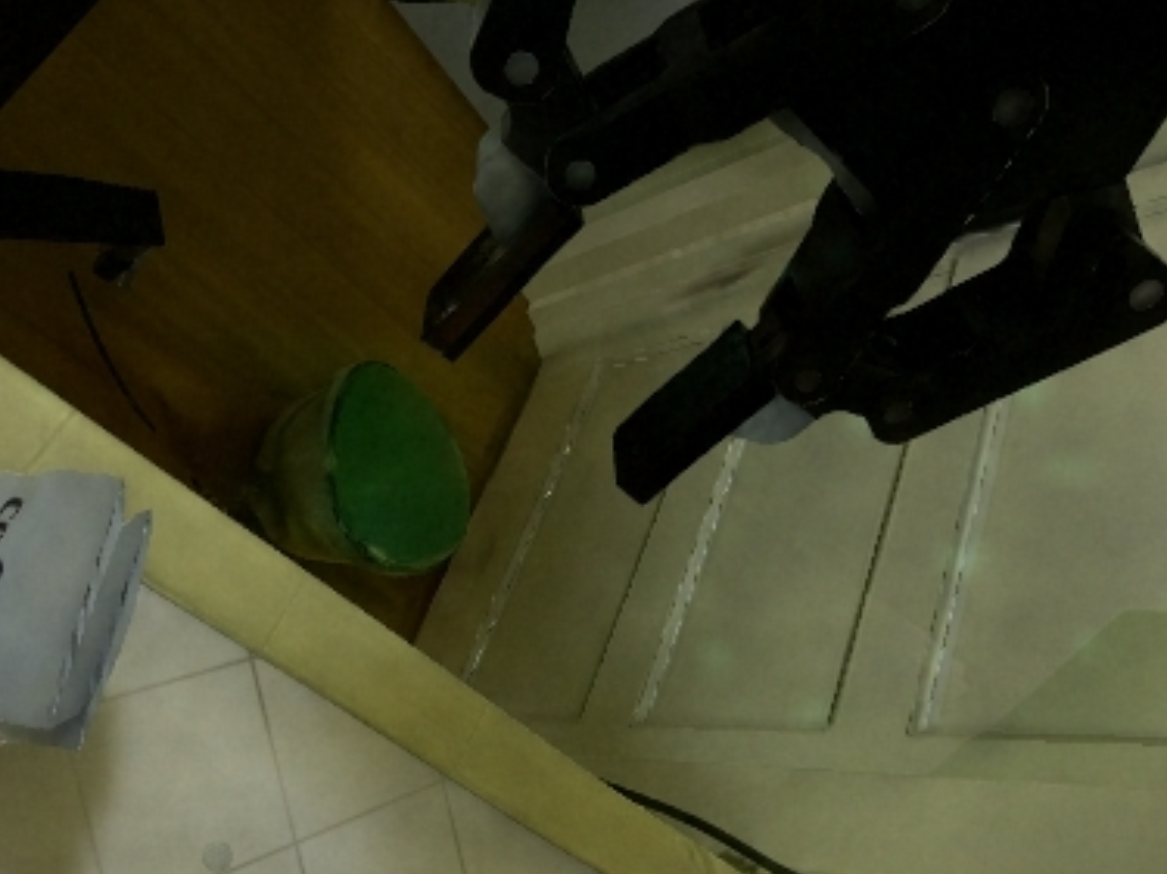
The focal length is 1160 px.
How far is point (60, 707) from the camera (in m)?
0.413
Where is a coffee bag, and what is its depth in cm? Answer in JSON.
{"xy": [26, 608], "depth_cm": 43.0}
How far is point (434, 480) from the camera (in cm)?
160.2
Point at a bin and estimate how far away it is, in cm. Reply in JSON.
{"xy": [315, 486], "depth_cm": 152.1}
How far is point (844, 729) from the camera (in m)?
1.161
